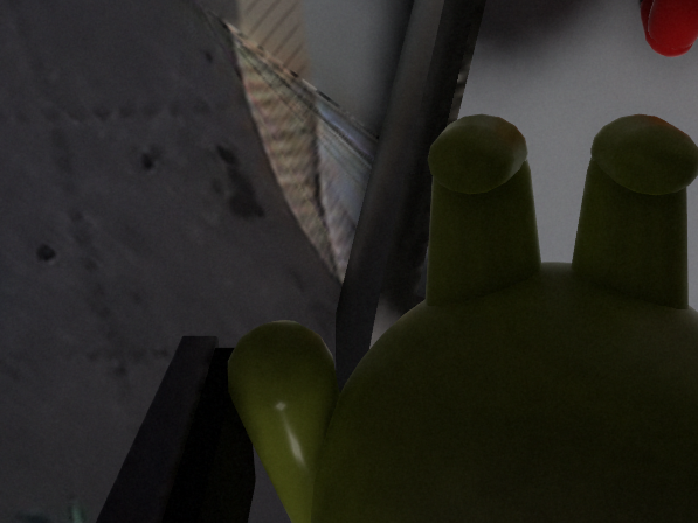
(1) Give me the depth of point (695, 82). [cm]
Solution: approx. 20.3 cm
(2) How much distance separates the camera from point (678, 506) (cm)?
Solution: approx. 8.6 cm
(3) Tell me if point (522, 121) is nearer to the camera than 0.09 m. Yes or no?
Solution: no
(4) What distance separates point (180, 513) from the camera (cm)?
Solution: approx. 9.2 cm
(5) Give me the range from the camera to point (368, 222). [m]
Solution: approx. 0.198 m
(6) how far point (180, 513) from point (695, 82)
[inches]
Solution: approx. 5.8 in
